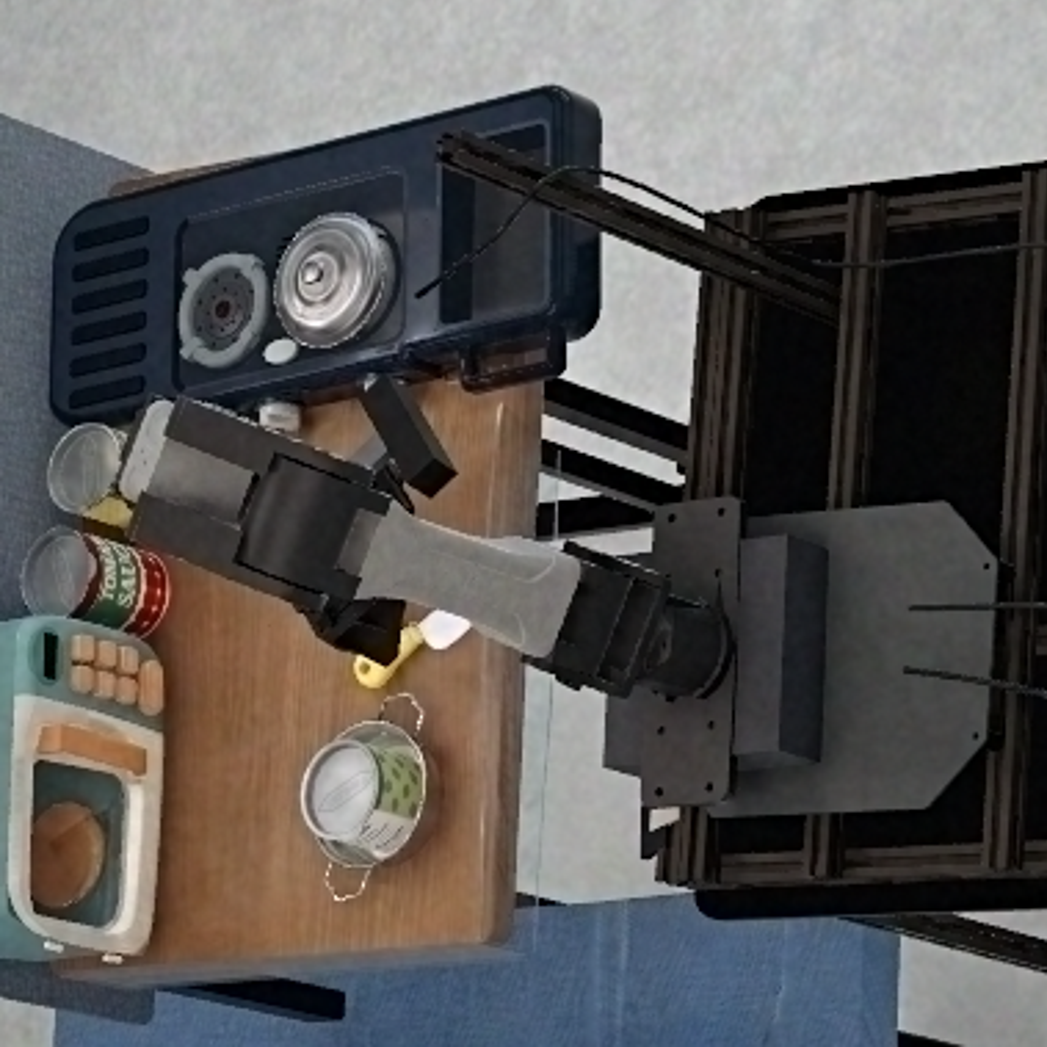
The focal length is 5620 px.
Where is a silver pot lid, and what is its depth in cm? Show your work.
Location: (338, 247)
Opposite edges: (299, 342), (360, 218)
Apparent size = sqrt((360 - 299)^2 + (342 - 218)^2) = 138 px
True size: about 9.4 cm
Distance from the camera = focal length * true size / apparent size = 5620 * 9.4 / 138 = 382.8 cm
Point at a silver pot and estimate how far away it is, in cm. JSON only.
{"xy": [435, 788], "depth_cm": 370.6}
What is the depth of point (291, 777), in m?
3.802
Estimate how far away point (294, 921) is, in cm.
377.1
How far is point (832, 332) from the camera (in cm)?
373.9
